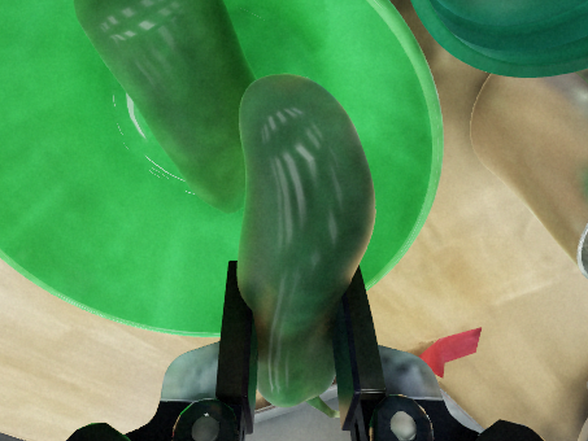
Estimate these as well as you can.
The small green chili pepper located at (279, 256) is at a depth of 8cm.
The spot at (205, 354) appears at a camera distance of 9cm.
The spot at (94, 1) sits 9cm from the camera.
